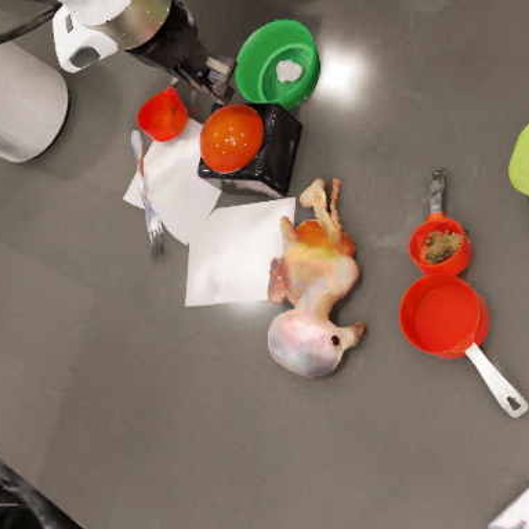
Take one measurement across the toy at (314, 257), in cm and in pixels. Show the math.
Actual span ~ 24.3 cm
Edge pixels: (312, 182), (318, 375)
Apparent span = sqrt((318 - 312)**2 + (375 - 182)**2) = 193 px
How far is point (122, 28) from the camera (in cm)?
72.6
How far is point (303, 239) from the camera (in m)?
0.942
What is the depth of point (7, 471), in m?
1.221
